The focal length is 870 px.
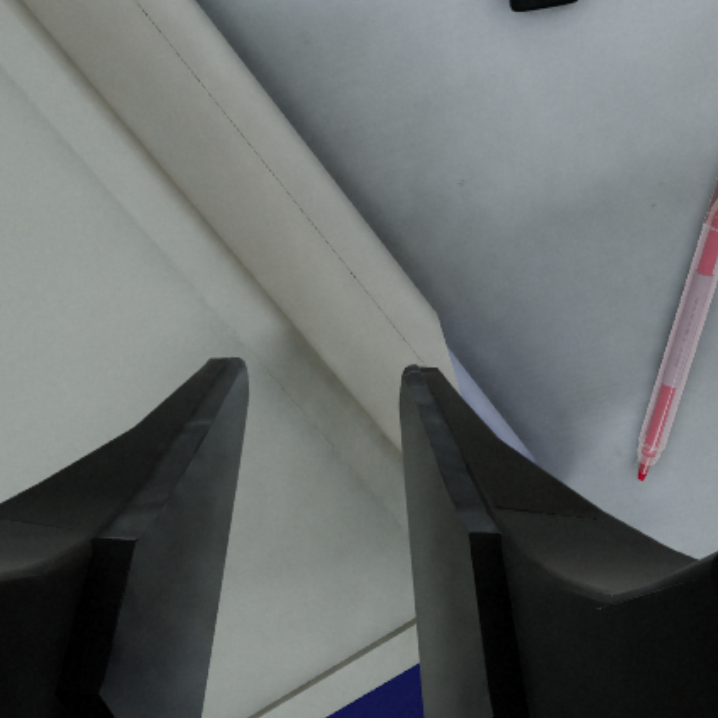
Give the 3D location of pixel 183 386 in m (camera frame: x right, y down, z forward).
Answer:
(-0.026, 0.004, 0.130)

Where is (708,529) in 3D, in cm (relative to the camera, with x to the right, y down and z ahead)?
(15.5, 7.4, 40.0)

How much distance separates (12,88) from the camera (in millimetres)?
150

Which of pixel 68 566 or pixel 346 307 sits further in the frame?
pixel 346 307

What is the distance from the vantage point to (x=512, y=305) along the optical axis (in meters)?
0.35

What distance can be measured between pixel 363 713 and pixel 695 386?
188 millimetres

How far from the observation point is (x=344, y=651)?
0.690 feet

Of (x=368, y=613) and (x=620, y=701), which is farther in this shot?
(x=368, y=613)

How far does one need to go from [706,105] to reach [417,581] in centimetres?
25.2

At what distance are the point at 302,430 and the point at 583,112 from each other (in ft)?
0.63

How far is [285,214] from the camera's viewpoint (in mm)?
221

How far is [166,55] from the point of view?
0.688 ft

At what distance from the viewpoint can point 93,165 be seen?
15.5 centimetres

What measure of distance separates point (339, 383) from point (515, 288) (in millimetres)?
183

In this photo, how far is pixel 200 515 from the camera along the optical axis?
11.2 centimetres

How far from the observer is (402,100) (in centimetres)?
31.0
